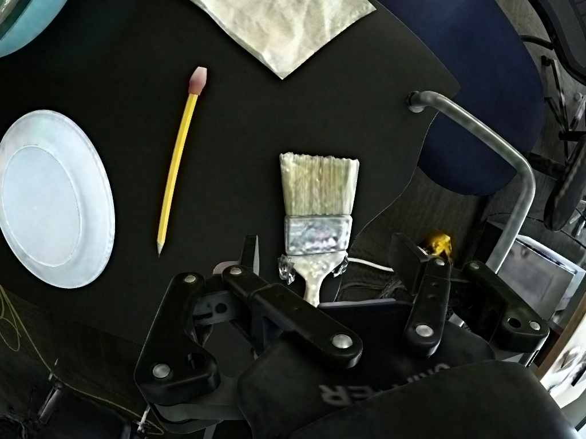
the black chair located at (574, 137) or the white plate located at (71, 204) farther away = black chair
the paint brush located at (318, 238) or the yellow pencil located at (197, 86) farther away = paint brush
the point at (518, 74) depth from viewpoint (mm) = 419
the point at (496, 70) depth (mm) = 413
